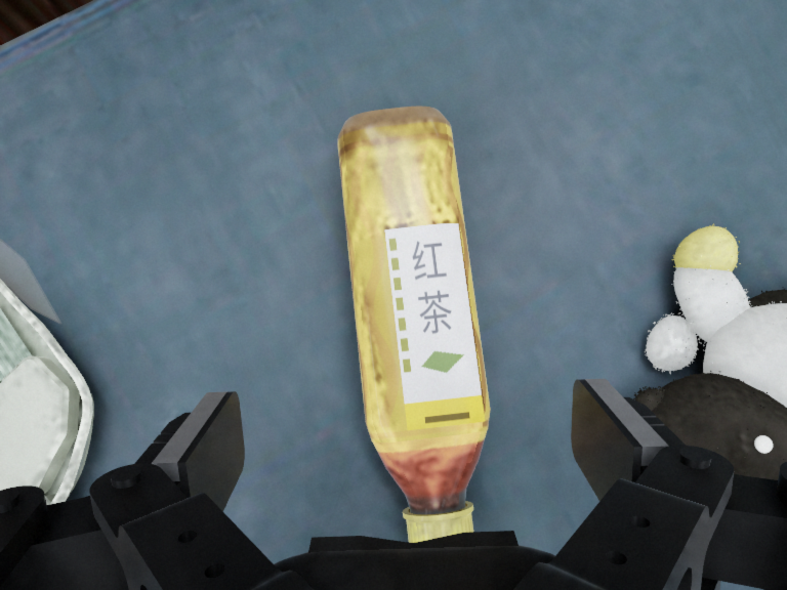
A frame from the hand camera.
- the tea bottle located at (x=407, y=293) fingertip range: 0.105 meters
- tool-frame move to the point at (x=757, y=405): right by 0.152 meters, down by 0.038 meters, forward by 0.084 meters
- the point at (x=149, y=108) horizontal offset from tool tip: left by 0.146 meters
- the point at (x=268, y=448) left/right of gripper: left
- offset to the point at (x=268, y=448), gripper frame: left by 0.068 meters, down by 0.083 meters, forward by 0.130 meters
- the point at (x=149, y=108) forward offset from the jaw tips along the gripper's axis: 0.208 meters
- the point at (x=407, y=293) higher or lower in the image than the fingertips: higher
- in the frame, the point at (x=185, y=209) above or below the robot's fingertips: above
